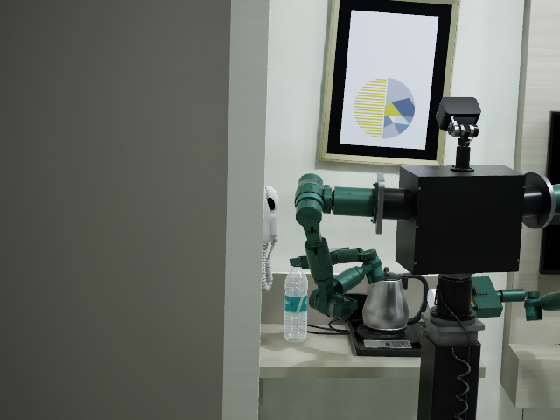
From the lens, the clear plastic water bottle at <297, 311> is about thirteen feet away.
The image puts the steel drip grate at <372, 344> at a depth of thirteen feet.
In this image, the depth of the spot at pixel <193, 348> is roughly eleven feet.
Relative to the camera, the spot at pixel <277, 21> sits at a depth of fourteen feet.
